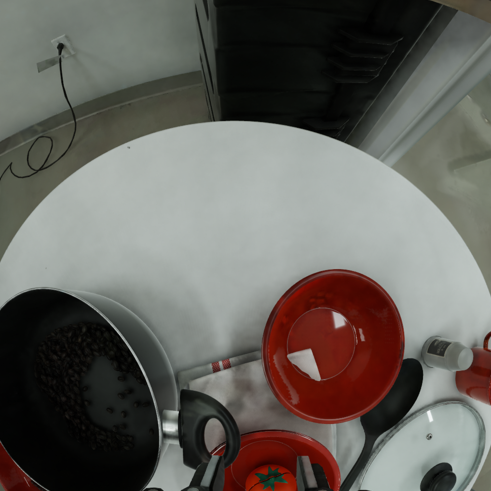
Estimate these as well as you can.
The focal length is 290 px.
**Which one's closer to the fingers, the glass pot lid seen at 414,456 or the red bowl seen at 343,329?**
red bowl

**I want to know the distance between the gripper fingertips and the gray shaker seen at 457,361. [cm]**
26.5

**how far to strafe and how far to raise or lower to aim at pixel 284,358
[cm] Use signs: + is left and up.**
(-2.4, 3.8)

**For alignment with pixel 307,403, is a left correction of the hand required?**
no

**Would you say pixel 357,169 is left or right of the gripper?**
right

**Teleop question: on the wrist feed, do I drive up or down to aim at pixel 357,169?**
up

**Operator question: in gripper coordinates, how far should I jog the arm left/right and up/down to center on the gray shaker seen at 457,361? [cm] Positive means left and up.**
(-23.0, 2.5)

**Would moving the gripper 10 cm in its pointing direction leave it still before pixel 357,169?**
yes

